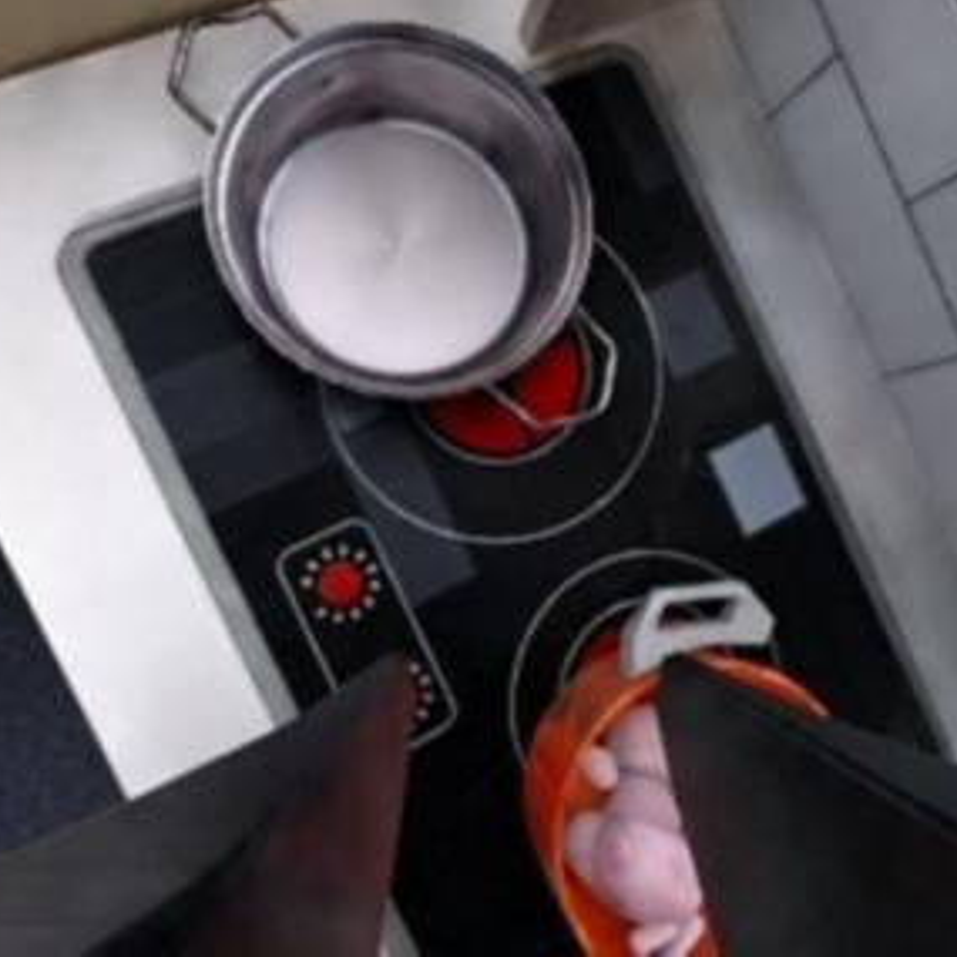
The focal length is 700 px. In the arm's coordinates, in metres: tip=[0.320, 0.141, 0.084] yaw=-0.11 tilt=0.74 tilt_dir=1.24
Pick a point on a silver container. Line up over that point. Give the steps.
Silver container: at (397, 270)
Spot straight below the gripper: (443, 596)
Offset right in the image ≈ -0.014 m
Offset up in the image ≈ 0.095 m
Image right, in the arm's axes = (cos(yaw), sin(yaw)) = (cos(-0.11), sin(-0.11)) = (0.994, -0.110)
Image up, in the arm's axes = (-sin(yaw), cos(yaw)) = (0.110, 0.994)
Move = offset right × image right + offset up × image up = -0.014 × (0.994, -0.110) + 0.095 × (0.110, 0.994) = (-0.003, 0.096) m
Target = tip + move = (0.320, 0.141) + (-0.003, 0.096) = (0.317, 0.237) m
Length of the move = √((-0.003)² + 0.096²) = 0.096 m
Lined up already (within 0.02 m)? 0.096 ≥ 0.02, so no
